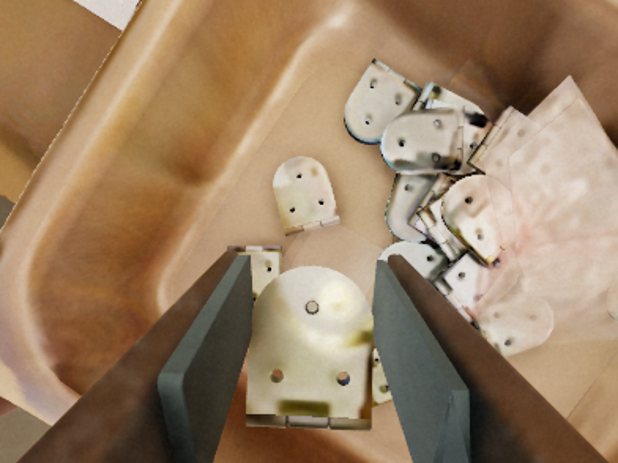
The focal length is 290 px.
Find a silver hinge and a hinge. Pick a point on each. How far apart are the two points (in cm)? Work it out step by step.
Silver hinge: at (416, 126), depth ≈ 15.6 cm
Hinge: at (308, 362), depth ≈ 7.6 cm
Difference across the image ≈ 11.4 cm
Depth difference = 15.6 − 7.6 = 8.0 cm
Distance = √(difference across the image² + depth difference²) = √(11.4² + 8.0²) = 13.9 cm
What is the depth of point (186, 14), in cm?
10.8
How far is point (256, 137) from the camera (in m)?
0.175
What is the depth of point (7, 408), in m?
0.455
